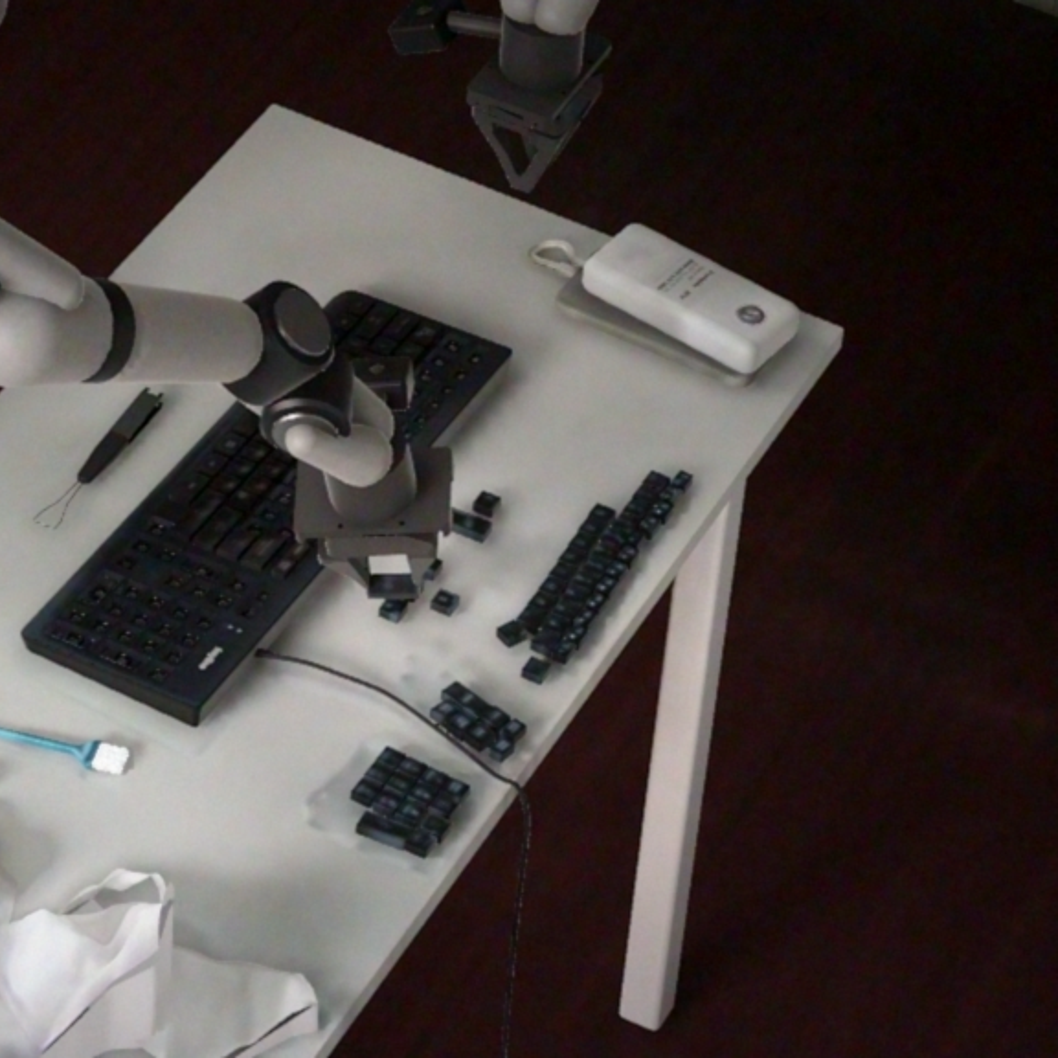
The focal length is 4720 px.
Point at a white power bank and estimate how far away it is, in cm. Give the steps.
Location: (669, 269)
Opposite edges: (598, 249), (782, 346)
Apparent size = sqrt((782 - 598)^2 + (346 - 249)^2) = 208 px
Actual size: about 15.3 cm
Distance from the camera = focal length * actual size / apparent size = 4720 * 15.3 / 208 = 347.2 cm
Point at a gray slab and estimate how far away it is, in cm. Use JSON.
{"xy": [601, 313], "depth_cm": 339.3}
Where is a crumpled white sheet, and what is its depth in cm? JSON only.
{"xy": [109, 959], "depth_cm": 290.6}
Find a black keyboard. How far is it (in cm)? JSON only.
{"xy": [162, 630], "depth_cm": 313.6}
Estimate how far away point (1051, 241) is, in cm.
464.4
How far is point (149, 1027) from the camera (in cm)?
288.8
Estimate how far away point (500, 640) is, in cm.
316.1
